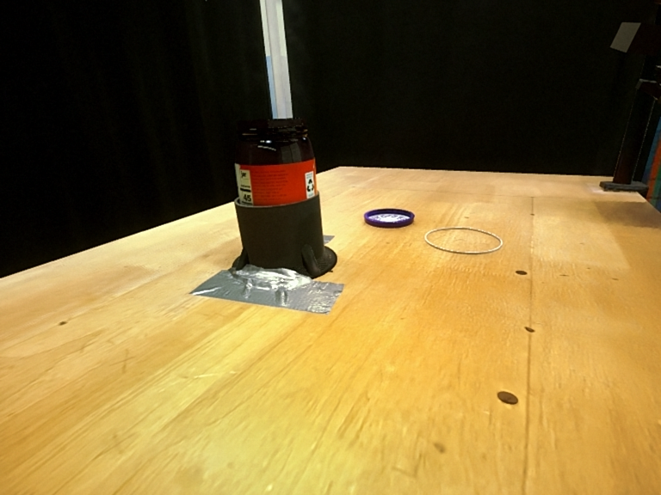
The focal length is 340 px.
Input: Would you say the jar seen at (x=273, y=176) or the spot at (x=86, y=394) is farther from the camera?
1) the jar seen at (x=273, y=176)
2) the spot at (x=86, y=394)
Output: 1) the jar seen at (x=273, y=176)
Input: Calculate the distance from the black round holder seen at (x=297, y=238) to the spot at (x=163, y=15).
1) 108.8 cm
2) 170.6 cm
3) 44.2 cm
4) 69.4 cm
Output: 4) 69.4 cm
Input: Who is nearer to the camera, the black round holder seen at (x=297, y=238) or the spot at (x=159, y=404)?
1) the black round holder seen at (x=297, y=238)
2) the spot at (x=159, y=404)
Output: 2) the spot at (x=159, y=404)
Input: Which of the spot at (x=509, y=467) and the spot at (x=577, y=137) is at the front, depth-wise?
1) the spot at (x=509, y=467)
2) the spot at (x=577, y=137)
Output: 1) the spot at (x=509, y=467)
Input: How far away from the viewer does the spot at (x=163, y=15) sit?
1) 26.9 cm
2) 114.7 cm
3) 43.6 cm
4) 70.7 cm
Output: 4) 70.7 cm
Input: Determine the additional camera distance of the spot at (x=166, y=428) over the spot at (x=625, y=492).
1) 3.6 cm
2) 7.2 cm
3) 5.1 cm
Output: 1) 3.6 cm
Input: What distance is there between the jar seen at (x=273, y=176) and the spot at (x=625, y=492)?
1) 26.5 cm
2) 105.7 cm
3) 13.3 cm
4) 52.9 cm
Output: 1) 26.5 cm
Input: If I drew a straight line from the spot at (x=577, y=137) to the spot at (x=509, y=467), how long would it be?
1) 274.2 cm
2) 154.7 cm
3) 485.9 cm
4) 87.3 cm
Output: 4) 87.3 cm
